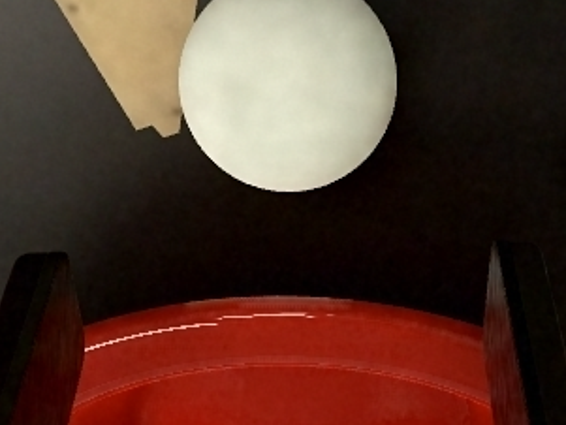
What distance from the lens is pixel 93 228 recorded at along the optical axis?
23.2cm

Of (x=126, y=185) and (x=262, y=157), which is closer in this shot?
(x=262, y=157)

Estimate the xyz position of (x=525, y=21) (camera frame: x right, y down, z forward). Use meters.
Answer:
(0.048, -0.038, 0.193)

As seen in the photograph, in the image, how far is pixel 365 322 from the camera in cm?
17.7

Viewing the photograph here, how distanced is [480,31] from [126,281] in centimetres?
10.5

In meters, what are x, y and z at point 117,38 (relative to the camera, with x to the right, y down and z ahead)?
(-0.033, -0.035, 0.200)

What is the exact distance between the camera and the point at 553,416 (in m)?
0.106

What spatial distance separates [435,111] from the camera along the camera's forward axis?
0.208m

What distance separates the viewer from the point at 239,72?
0.162m

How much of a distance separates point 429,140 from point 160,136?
58mm

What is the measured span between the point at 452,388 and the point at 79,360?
0.257 feet

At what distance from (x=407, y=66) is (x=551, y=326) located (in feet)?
0.311

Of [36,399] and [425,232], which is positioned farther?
[425,232]

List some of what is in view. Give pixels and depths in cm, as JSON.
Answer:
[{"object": "white ball", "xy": [279, 110], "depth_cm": 16.1}]

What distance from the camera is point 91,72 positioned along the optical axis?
20.5 cm

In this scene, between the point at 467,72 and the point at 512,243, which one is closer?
the point at 512,243

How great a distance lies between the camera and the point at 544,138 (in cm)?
21.1

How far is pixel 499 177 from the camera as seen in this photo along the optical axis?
0.714ft
